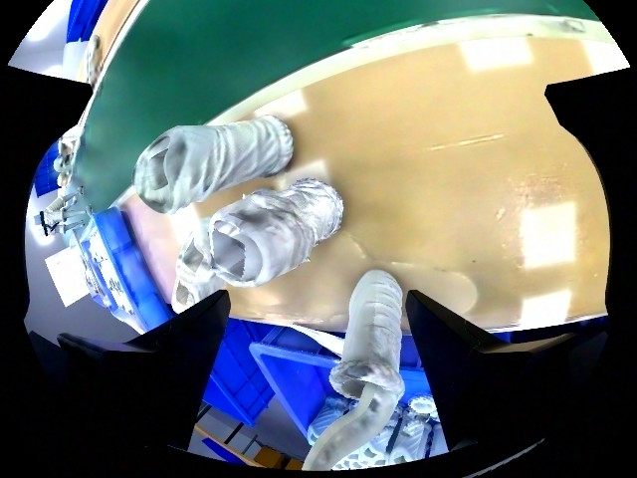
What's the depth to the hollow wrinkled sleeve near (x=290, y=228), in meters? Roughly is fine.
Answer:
0.17 meters
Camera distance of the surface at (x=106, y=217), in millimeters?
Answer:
456 millimeters
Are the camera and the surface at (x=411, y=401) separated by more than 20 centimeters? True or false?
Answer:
True
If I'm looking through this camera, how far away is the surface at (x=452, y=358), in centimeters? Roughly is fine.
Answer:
7 centimeters
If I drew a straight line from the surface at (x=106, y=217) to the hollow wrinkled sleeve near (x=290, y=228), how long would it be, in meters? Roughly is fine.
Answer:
0.59 meters
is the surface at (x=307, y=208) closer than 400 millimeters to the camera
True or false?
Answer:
True
